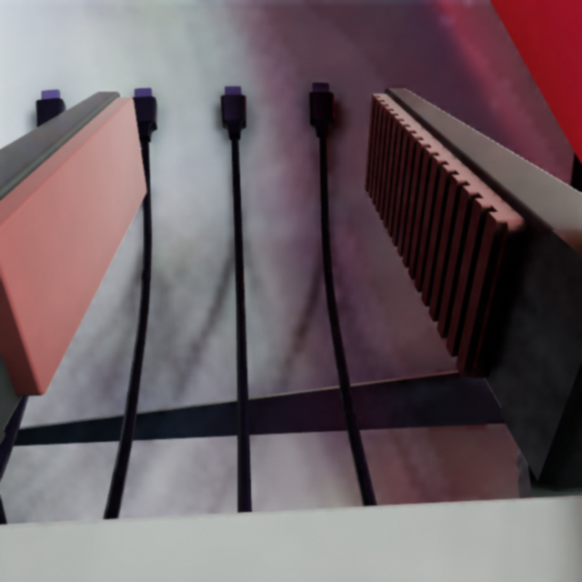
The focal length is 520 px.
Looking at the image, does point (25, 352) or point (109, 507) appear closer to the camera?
point (25, 352)

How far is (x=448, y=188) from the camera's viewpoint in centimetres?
6.9

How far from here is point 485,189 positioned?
2.44 inches

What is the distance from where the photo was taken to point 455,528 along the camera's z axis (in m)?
0.023

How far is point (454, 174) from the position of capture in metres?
0.068

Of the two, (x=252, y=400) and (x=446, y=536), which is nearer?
(x=446, y=536)

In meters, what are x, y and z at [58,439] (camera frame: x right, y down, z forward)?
(-0.071, 0.045, 0.159)

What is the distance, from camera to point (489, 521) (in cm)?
2.3

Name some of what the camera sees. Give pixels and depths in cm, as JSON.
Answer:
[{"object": "cable plug", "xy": [321, 97], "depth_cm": 20.6}, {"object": "black cord", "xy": [243, 452], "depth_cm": 11.5}]

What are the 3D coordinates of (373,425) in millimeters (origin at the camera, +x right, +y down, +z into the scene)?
(26, 43, 167)

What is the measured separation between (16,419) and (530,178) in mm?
123

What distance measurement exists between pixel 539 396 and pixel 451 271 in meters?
0.021

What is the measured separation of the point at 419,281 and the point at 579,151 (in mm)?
139

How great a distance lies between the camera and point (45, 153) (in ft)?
0.238

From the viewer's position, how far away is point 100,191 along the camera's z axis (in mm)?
86

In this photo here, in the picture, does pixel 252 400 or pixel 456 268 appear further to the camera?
pixel 252 400

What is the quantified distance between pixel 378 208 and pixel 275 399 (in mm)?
82

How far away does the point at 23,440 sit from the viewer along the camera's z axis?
15.9 cm
